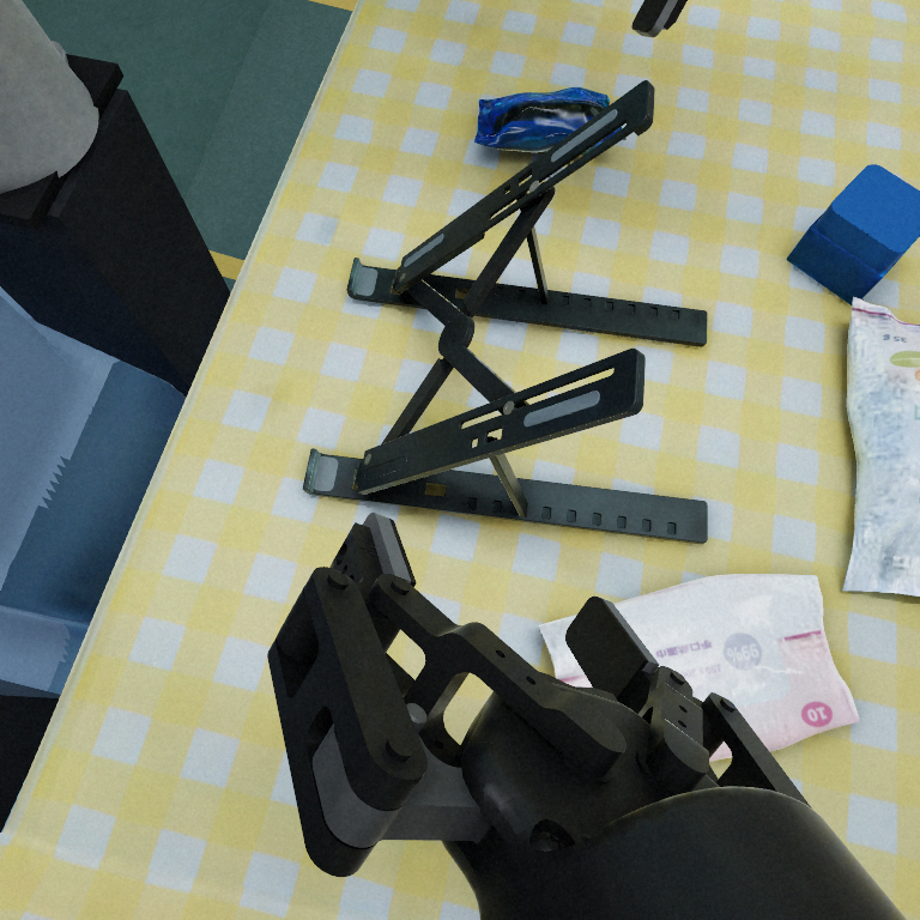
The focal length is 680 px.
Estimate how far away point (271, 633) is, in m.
0.42
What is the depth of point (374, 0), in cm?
62.8
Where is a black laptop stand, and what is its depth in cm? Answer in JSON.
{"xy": [399, 473], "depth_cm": 39.8}
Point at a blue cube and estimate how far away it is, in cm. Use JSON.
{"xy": [864, 227], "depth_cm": 46.8}
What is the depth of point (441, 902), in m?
0.37
